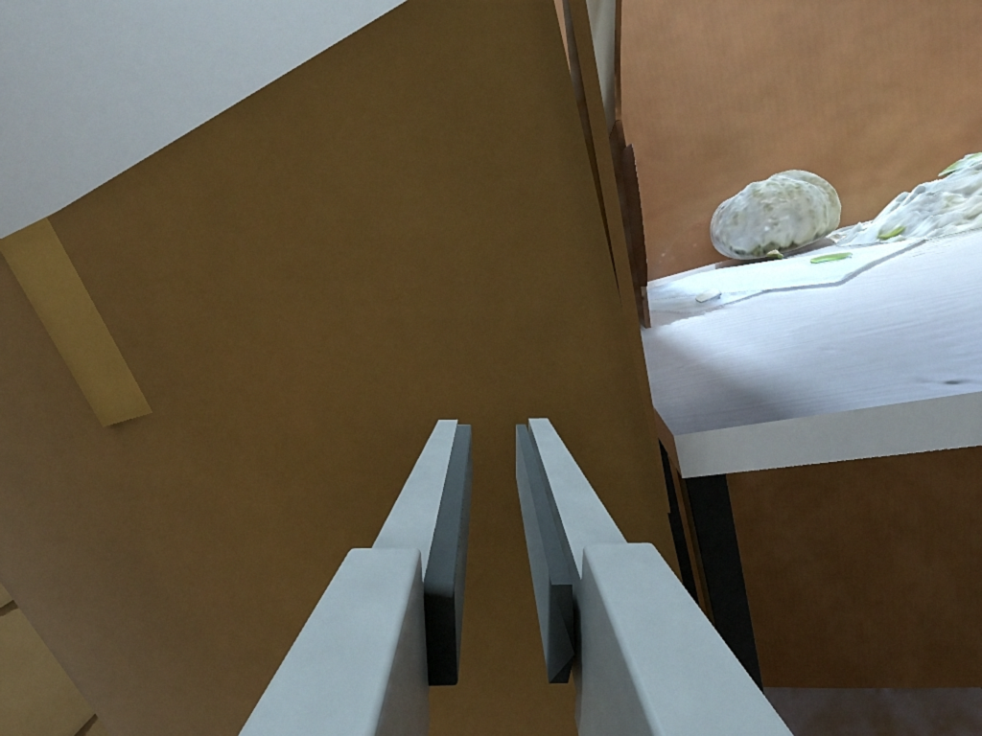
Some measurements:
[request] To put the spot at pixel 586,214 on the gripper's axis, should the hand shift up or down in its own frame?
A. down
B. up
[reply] B. up
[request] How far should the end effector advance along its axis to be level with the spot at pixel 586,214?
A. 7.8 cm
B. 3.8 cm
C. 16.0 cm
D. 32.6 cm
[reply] B. 3.8 cm
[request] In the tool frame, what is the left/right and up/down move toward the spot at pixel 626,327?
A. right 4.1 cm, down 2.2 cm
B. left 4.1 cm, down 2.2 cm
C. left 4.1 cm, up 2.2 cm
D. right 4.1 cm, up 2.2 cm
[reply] D. right 4.1 cm, up 2.2 cm
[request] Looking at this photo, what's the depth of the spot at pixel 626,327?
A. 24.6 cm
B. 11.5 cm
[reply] B. 11.5 cm
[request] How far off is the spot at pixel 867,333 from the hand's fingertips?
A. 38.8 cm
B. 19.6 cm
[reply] B. 19.6 cm
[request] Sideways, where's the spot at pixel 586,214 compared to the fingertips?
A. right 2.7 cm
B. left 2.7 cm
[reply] A. right 2.7 cm
